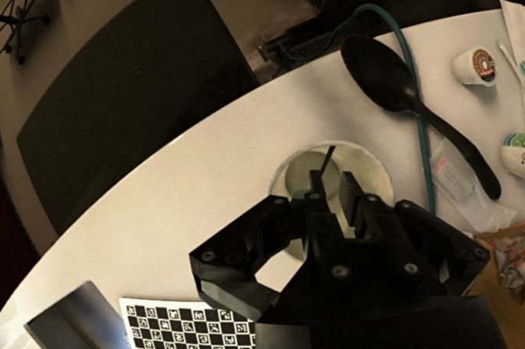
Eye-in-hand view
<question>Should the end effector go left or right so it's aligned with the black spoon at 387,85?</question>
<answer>Right, I think.</answer>
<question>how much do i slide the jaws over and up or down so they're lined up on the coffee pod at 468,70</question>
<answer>It needs 17.7 cm right and 10.7 cm up.</answer>
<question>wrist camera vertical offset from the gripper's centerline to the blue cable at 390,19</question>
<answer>I'd say 15.2 cm up.</answer>
